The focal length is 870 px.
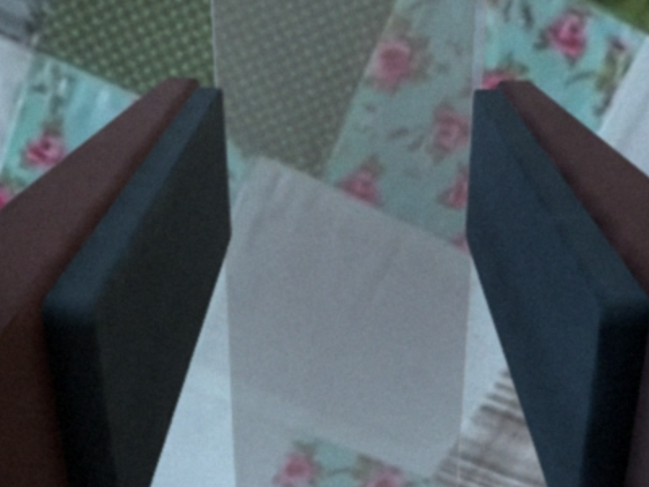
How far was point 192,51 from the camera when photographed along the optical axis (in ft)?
0.86

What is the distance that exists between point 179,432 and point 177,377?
24.0cm

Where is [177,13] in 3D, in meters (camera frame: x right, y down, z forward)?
(-0.042, -0.066, 0.257)

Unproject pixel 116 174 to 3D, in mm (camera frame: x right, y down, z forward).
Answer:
(-17, -6, 72)

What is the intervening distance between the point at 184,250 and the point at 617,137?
8.44 inches

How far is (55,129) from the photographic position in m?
0.27

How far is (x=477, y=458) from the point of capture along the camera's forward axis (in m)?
0.31

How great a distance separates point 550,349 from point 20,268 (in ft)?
0.12

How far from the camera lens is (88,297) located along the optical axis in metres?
0.05

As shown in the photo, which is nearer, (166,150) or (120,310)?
(120,310)

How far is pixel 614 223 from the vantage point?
61 millimetres

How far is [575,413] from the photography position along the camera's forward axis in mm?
57

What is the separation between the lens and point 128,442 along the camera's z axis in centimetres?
6.0

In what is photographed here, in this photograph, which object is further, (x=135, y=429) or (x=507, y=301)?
(x=507, y=301)

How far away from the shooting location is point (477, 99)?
0.10 metres

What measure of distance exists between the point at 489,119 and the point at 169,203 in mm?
38

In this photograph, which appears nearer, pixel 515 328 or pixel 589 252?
pixel 589 252
